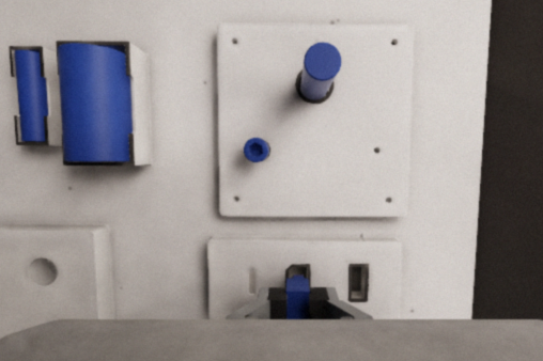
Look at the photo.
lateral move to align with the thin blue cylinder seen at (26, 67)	6 in left.
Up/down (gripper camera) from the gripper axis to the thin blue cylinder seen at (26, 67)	Up.
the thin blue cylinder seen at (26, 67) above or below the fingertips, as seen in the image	Above.
